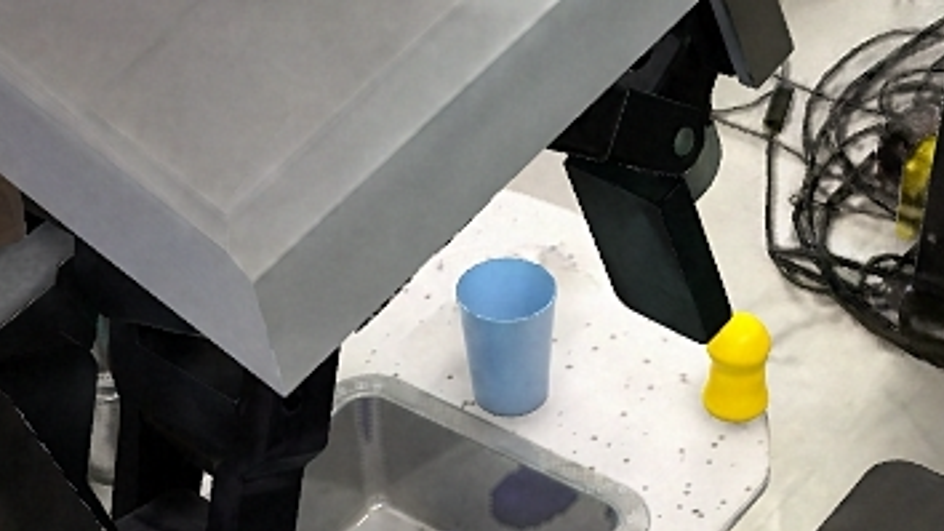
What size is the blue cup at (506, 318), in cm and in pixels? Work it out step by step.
Physical size ≈ 7.7 cm
Opposite edges: (506, 256), (506, 415)
Size in pixels = 415 - 256 = 159 px
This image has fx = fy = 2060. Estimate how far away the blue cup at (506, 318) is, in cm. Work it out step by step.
Distance = focal length * physical size / size in pixels = 2060 * 7.7 / 159 = 99.8 cm
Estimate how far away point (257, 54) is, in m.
0.152
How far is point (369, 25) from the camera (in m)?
0.153
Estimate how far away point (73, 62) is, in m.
0.150
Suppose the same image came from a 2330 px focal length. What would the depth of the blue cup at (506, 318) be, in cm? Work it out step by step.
Distance = focal length * physical size / size in pixels = 2330 * 7.7 / 159 = 112.8 cm
